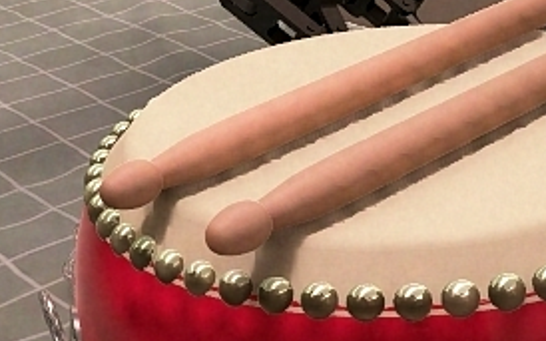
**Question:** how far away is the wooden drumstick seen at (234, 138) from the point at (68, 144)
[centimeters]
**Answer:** 40.4 cm or so.

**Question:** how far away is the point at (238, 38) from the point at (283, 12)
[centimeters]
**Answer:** 22.3 cm or so.

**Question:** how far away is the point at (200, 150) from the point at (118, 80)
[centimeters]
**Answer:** 50.1 cm or so.

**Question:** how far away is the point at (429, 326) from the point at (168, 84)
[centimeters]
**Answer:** 54.3 cm or so.

